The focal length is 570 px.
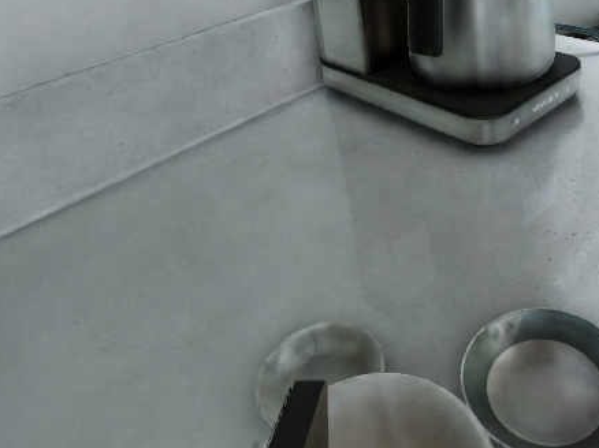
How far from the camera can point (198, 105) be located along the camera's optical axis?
1.959ft

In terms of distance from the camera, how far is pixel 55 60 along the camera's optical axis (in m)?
0.525

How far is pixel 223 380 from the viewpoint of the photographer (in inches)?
14.62

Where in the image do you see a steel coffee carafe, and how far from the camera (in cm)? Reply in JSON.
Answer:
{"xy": [460, 19], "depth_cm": 47.6}

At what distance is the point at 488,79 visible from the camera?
0.498 metres

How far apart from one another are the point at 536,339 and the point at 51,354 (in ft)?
0.988

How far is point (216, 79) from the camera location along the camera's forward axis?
0.596 m

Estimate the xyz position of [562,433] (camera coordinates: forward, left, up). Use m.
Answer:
(0.284, -0.133, -0.104)

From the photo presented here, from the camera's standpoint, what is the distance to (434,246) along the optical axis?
417mm

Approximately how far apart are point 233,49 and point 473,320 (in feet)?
1.242

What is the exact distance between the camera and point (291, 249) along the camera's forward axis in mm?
451

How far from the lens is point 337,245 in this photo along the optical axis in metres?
0.443

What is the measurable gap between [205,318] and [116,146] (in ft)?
0.747

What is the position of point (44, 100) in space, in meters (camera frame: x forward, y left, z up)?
(0.515, 0.199, 0.107)

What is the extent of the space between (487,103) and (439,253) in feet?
0.554
